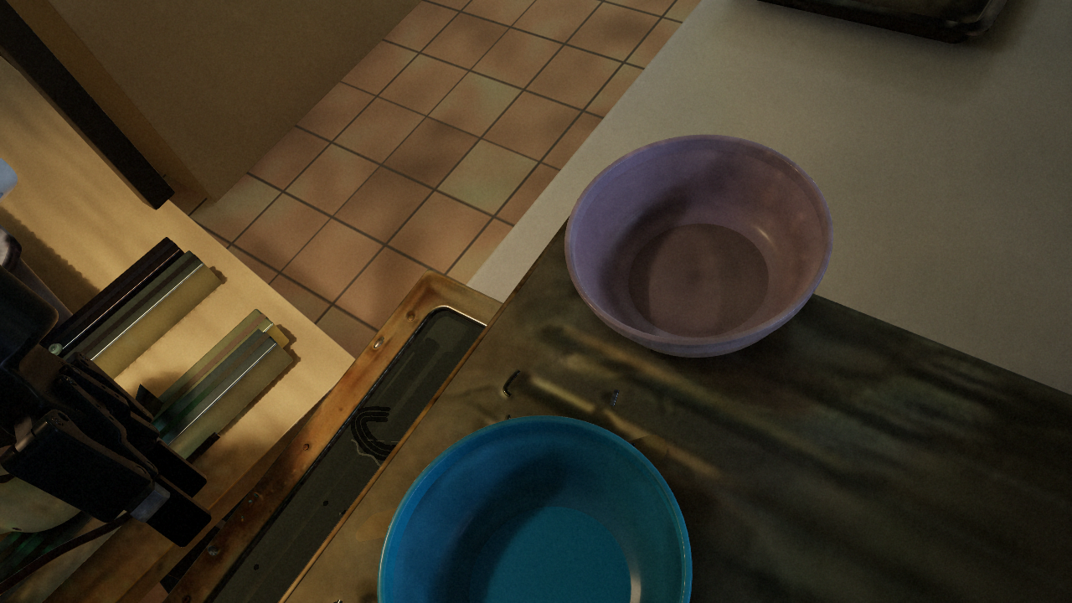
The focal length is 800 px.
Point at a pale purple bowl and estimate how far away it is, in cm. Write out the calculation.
Pixel: (703, 260)
Opposite edges: (593, 313), (805, 172)
Span in the image = sqrt((805 - 593)^2 + (313 - 172)^2) = 255 px
Actual span ≈ 11.8 cm
Depth = focal length * actual span / span in the image = 800 * 11.8 / 255 = 37.0 cm
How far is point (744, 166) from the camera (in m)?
0.389
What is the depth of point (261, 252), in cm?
213.2
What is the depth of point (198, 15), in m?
2.006
